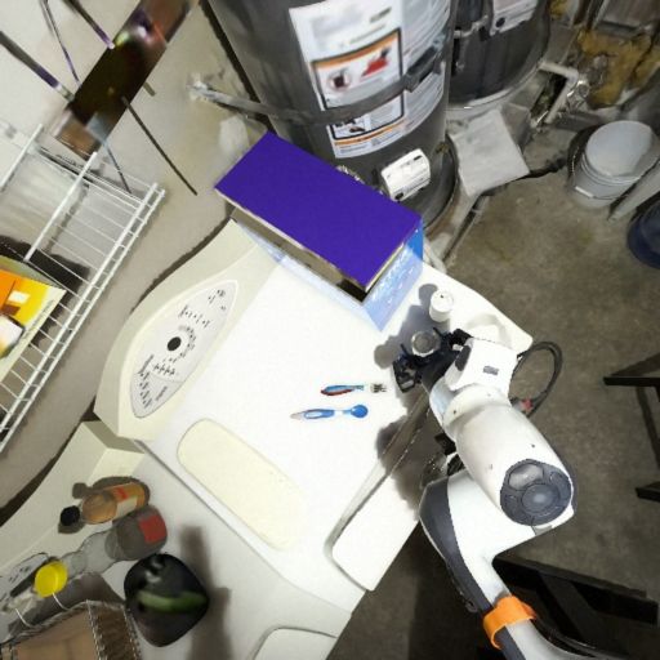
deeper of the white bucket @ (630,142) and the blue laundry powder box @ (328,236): The white bucket.
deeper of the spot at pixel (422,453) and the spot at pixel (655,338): The spot at pixel (655,338).
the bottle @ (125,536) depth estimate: 69.8 cm.
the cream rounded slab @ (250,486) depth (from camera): 76.2 cm.
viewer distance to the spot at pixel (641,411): 141.3 cm.
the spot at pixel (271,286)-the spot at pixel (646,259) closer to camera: The spot at pixel (271,286).
